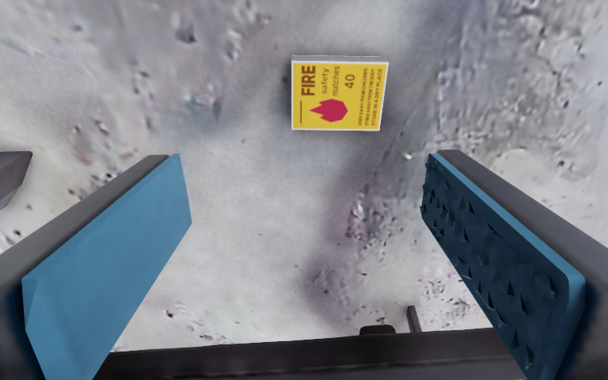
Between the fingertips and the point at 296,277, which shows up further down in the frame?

The point at 296,277

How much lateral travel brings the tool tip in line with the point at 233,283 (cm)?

Left 5.7 cm

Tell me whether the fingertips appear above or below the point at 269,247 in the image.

Above

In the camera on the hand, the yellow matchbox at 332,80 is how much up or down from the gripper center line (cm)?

Up 1.8 cm

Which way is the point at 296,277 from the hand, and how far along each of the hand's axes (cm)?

Left 0.7 cm; down 13.3 cm; forward 14.2 cm

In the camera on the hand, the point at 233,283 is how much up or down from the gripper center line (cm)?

Down 13.9 cm

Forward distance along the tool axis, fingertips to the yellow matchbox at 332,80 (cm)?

Approx. 10.0 cm

